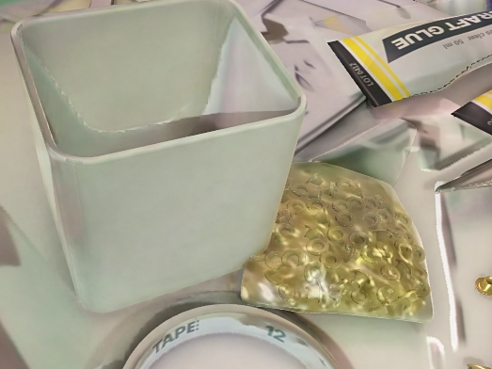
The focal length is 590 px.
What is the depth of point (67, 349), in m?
0.217
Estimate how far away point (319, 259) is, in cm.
23.1
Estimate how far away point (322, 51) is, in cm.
33.7
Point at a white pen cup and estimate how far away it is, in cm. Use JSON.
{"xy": [181, 107], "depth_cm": 26.6}
